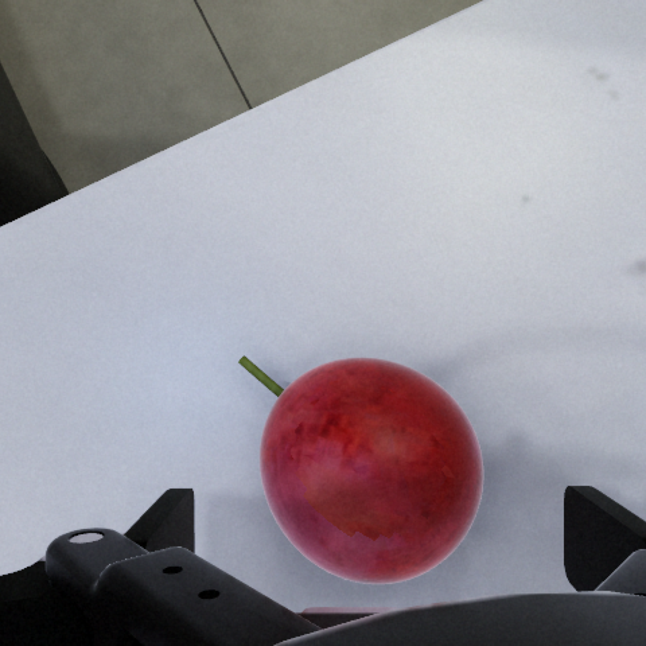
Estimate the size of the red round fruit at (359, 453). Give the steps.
Real size ≈ 5.8 cm
Endpoints: (357, 582), (362, 358)
Apparent size = √((362 - 357)² + (582 - 358)²) = 224 px
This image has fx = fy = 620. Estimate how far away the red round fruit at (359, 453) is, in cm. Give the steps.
Depth = focal length × real size / apparent size = 620 × 5.8 / 224 = 16.1 cm
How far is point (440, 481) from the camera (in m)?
0.153
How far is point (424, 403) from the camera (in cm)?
16.2
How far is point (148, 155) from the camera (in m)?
0.792
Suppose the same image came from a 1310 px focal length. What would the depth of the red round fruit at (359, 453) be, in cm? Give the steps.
Depth = focal length × real size / apparent size = 1310 × 5.8 / 224 = 33.9 cm
